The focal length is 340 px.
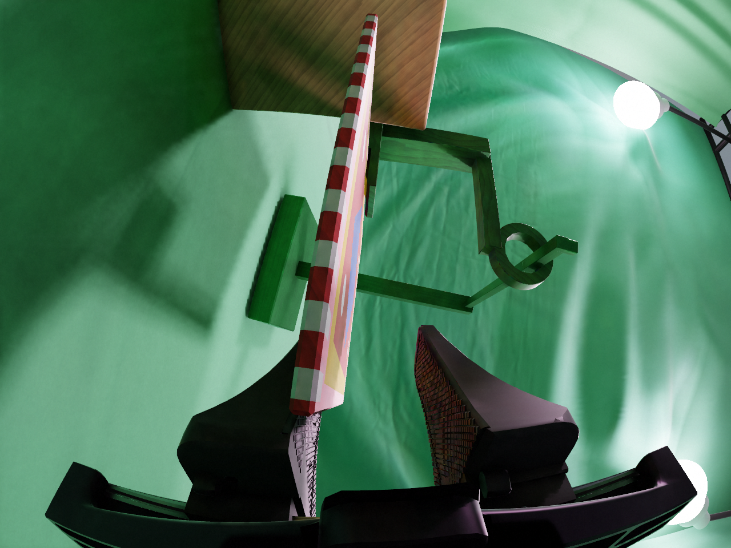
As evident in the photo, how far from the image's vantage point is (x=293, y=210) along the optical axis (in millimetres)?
276

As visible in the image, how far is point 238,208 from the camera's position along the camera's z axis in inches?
8.14

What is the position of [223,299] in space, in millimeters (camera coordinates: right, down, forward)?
(-95, 17, 212)

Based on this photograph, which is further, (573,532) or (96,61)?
(96,61)

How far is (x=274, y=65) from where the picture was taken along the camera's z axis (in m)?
0.141

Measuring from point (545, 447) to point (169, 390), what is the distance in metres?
0.181

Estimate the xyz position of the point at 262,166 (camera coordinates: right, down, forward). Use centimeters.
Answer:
(-7.4, -7.8, 22.7)

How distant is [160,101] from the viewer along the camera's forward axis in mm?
109

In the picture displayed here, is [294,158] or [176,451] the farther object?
[294,158]

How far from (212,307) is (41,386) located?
0.418ft

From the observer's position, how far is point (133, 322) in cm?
12.4

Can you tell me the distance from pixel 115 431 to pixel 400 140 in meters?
0.205

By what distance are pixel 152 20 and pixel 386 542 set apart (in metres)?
0.161

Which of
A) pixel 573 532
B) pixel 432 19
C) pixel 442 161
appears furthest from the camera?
pixel 442 161

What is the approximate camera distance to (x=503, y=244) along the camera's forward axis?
15.4cm

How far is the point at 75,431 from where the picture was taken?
8.7 cm

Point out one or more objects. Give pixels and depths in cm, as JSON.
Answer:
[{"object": "green stand", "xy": [280, 297], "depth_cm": 26.8}, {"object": "hanger", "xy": [417, 145], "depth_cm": 17.3}, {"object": "red rectangular board", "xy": [318, 340], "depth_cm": 5.2}]

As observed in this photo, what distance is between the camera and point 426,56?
12.5 centimetres
